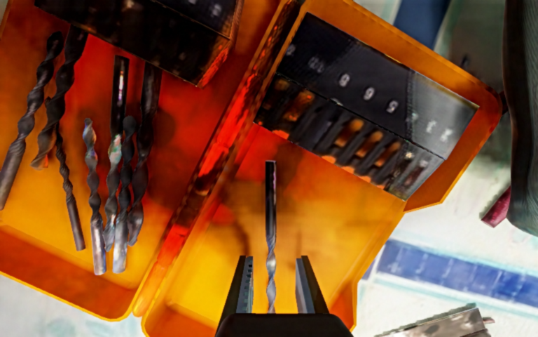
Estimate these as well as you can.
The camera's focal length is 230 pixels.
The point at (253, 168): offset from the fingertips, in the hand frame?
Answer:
Left 1 cm, up 6 cm, forward 1 cm.
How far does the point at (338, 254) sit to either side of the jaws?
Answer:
Right 4 cm.
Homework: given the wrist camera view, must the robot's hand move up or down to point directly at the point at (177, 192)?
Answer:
Up.
